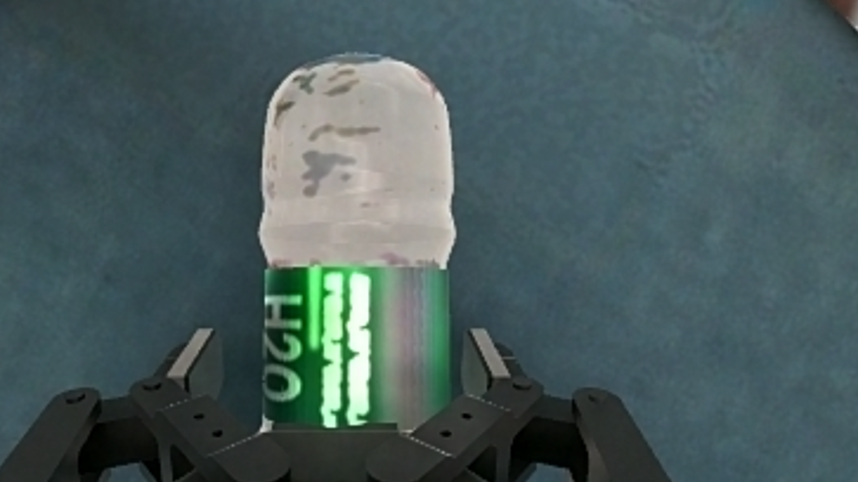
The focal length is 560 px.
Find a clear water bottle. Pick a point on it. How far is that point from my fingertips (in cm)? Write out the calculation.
Where the fingertips would meet: at (342, 349), depth ≈ 20.4 cm
Clear water bottle: at (339, 242), depth ≈ 16.3 cm
Forward = object depth - fingertip depth = 16.3 - 20.4 = -4.1 cm
Right of the fingertips ≈ 0.0 cm
Down from the fingertips ≈ -3.7 cm
Straight-line distance = √(forward² + right² + down²) = √((-4.1)² + 0.0² + (-3.7)²) = 5.5 cm
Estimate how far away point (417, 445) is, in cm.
11.4
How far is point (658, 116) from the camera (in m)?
0.232
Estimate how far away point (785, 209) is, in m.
0.229
